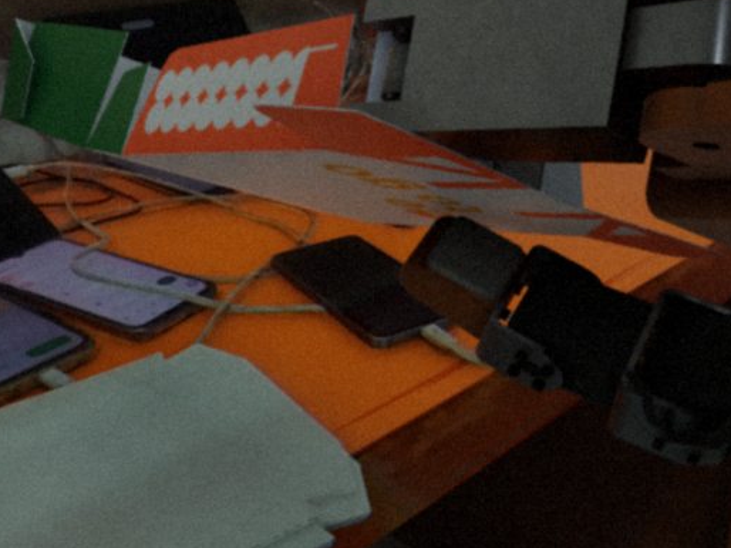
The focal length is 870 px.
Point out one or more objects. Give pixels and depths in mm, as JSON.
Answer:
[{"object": "charging cables", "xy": [91, 248], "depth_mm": 671}, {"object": "flat cardboard blanks", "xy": [174, 484], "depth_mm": 425}]

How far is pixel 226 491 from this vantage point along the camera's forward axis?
0.42 m

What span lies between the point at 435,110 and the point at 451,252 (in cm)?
9.3

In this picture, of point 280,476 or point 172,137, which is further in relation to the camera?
point 280,476

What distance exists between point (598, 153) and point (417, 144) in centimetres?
3.8

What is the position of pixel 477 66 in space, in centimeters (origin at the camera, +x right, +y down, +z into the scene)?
(2.1, -3.9, 16.4)

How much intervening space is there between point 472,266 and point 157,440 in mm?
263

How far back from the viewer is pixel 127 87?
30.8 centimetres

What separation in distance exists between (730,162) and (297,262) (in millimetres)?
522

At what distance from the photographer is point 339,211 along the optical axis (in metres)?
0.33

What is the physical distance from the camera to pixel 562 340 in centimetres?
24.6

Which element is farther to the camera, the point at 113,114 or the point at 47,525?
the point at 47,525

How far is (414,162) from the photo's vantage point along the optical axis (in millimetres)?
202

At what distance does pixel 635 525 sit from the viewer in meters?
1.17

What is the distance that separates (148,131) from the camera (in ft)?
0.91

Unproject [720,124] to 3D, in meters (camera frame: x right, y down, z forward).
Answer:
(0.054, -0.023, 0.128)

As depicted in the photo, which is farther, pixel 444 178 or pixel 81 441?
pixel 81 441

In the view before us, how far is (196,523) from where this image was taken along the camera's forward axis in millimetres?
399
